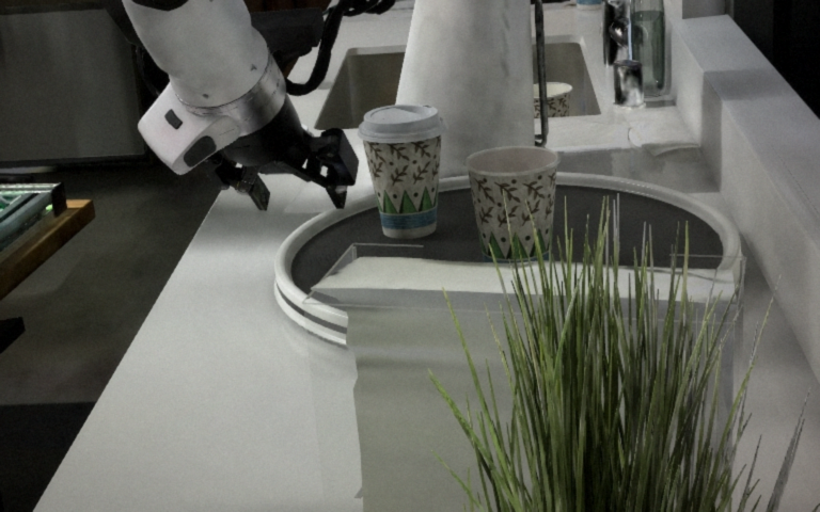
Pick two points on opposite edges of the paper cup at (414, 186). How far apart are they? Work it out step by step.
Physical size: about 6.5 cm
Endpoints: (374, 190), (438, 185)
Size in pixels = sqrt((438 - 374)^2 + (190 - 185)^2) = 64 px
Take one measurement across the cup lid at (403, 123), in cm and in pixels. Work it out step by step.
Physical size: about 8.9 cm
Endpoints: (360, 123), (446, 123)
Size in pixels = 446 - 360 = 86 px
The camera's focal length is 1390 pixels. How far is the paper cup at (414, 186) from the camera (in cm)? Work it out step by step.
Distance from the camera = focal length * physical size / size in pixels = 1390 * 6.5 / 64 = 141.2 cm
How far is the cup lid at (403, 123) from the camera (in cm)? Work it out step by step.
Distance from the camera = focal length * physical size / size in pixels = 1390 * 8.9 / 86 = 143.8 cm
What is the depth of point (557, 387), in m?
0.589
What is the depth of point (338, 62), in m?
2.343
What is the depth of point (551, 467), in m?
0.521
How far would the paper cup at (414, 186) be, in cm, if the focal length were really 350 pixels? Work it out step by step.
Distance from the camera = focal length * physical size / size in pixels = 350 * 6.5 / 64 = 35.5 cm
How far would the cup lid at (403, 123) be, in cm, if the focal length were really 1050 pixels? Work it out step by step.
Distance from the camera = focal length * physical size / size in pixels = 1050 * 8.9 / 86 = 108.7 cm
